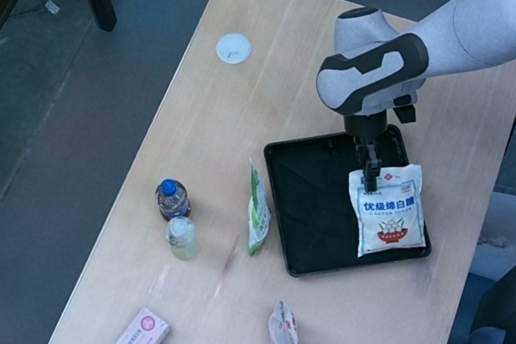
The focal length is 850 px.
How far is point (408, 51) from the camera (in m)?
1.18
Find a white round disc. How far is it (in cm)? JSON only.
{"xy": [234, 44], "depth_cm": 188.4}
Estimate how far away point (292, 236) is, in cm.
169.0
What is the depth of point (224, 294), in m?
1.66
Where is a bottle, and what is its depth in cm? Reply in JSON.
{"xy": [181, 250], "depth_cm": 162.5}
